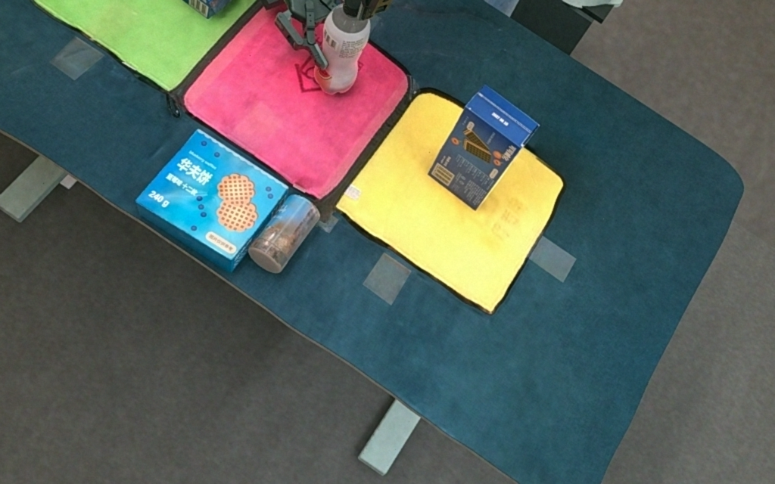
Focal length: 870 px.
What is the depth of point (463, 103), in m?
1.481
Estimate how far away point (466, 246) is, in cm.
138.0
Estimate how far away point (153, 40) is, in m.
1.403
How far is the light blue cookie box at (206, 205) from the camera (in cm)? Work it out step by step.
True size ~ 15.5 cm
Opposite edges: (183, 242), (239, 155)
Size in the image = sqrt((239 - 183)**2 + (242 - 155)**2) = 103 px
Depth = focal length * true size / size in the image = 870 * 15.5 / 103 = 130.9 cm
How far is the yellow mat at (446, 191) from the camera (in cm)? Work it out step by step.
True size ~ 30.4 cm
Opposite edges: (377, 145), (533, 249)
Size in the image = sqrt((533 - 377)**2 + (249 - 145)**2) = 187 px
Depth = focal length * true size / size in the image = 870 * 30.4 / 187 = 141.4 cm
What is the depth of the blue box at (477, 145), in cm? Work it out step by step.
True size ~ 9.9 cm
Opposite edges: (453, 128), (507, 167)
Size in the image = sqrt((507 - 453)**2 + (167 - 128)**2) = 67 px
Depth = focal length * true size / size in the image = 870 * 9.9 / 67 = 128.6 cm
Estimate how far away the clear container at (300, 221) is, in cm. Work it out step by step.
True size ~ 5.6 cm
Opposite edges: (275, 214), (306, 236)
Size in the image = sqrt((306 - 275)**2 + (236 - 214)**2) = 38 px
Depth = focal length * true size / size in the image = 870 * 5.6 / 38 = 128.2 cm
